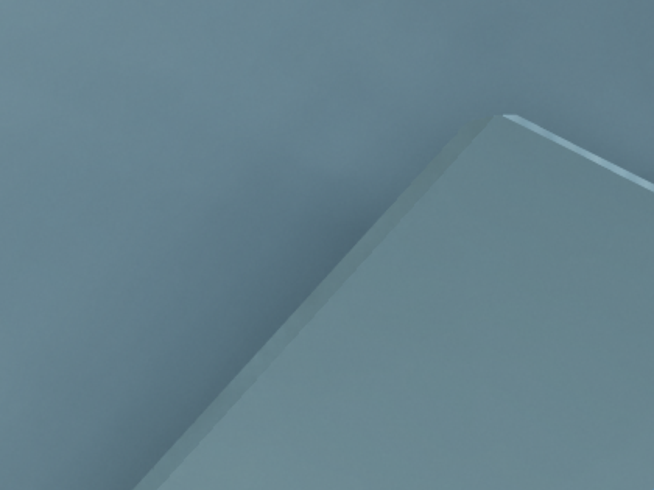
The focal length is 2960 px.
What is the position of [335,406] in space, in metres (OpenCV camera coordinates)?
(0.001, 0.021, 0.388)

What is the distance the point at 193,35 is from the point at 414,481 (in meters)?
0.12

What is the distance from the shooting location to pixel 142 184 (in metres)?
0.46

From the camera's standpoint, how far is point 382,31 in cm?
47.9

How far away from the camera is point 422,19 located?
481mm

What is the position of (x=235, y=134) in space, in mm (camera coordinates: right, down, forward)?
(-14, -17, 466)

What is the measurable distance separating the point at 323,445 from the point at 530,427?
0.089ft

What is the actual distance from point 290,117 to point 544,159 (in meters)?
0.07

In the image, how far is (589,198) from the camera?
1.345 feet

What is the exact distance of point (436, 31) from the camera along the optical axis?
479 millimetres

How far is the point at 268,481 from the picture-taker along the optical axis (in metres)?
0.38

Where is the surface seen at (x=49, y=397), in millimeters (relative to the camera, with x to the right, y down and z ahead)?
(-41, 22, 434)

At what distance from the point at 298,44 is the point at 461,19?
0.03 m

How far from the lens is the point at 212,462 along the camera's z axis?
38.3 centimetres

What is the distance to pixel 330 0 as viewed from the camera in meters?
0.48

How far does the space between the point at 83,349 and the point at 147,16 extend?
68 mm

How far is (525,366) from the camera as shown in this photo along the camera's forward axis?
1.286 feet

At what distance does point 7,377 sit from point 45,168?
1.60 inches
